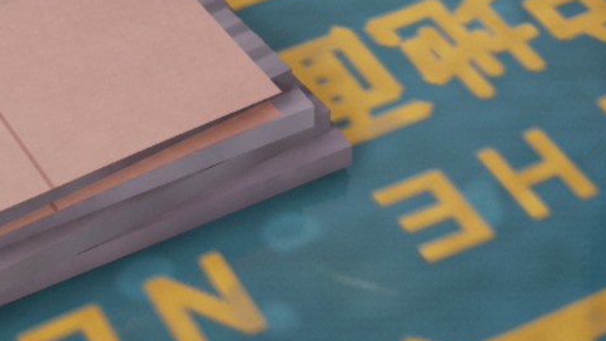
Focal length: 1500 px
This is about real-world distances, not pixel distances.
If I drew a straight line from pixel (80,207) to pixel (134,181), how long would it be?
1.3cm
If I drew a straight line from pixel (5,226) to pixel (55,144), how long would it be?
2.0cm
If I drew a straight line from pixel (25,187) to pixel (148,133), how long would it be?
2.9cm
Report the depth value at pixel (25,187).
30.8cm
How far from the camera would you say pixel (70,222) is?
32.0cm
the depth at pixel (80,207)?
31.9cm
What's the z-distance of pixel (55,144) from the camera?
31.7cm
